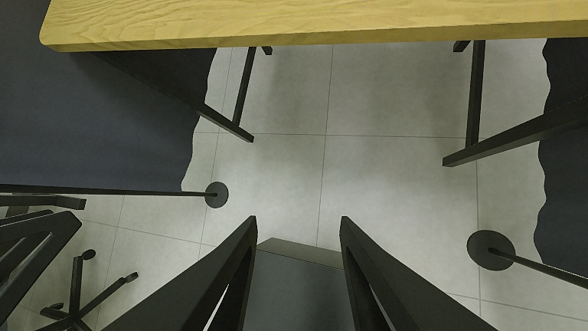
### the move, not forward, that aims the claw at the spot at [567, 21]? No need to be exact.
right 22 cm; up 11 cm

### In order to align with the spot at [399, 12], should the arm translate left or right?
right

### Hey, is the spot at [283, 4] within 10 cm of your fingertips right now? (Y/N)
N

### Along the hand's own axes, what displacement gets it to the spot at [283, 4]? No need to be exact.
left 2 cm; up 13 cm; forward 22 cm

